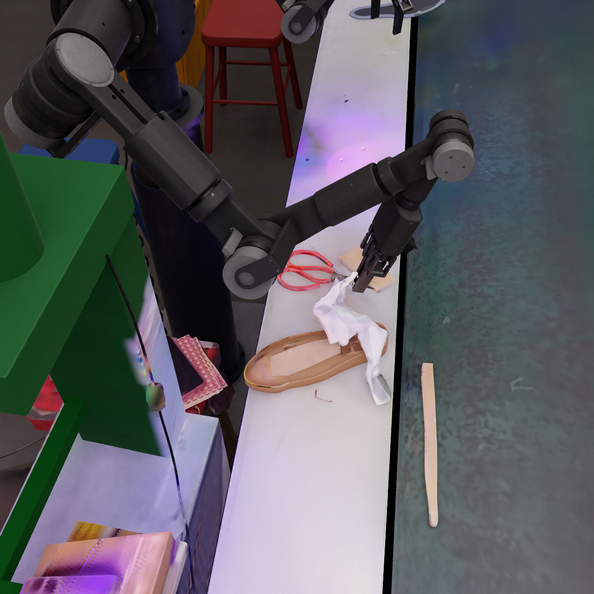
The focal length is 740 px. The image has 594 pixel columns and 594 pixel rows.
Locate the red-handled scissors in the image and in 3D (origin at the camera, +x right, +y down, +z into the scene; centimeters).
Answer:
[292, 268], at (-0.9, -5.5, 144.0)

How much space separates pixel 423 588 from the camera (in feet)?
3.558

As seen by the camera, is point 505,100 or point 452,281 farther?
point 505,100

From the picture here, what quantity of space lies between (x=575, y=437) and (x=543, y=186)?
2.126 ft

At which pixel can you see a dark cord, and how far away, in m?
[193, 581], 1.225 m

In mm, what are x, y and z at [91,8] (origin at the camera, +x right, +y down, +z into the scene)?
(-315, -443, 1136)

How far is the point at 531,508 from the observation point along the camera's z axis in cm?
116.0

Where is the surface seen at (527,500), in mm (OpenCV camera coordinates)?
(365, 321, 1170)

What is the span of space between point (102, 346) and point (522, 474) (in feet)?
2.277

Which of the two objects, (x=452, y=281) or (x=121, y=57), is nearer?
(x=121, y=57)

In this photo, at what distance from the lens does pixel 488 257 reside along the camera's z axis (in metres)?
1.523

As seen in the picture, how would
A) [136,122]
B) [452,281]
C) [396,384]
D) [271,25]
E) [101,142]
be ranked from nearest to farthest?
[136,122] < [396,384] < [452,281] < [101,142] < [271,25]

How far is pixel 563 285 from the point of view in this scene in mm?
1466

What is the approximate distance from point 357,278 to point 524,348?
0.348 meters

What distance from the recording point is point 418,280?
4.881 ft

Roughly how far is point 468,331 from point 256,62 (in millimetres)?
1939

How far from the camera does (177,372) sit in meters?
1.613

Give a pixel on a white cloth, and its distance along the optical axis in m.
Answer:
[340, 323], 1.272 m

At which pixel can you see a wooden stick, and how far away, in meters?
(429, 440), 1.239 meters

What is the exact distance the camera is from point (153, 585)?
3.133ft

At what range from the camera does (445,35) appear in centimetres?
210.8
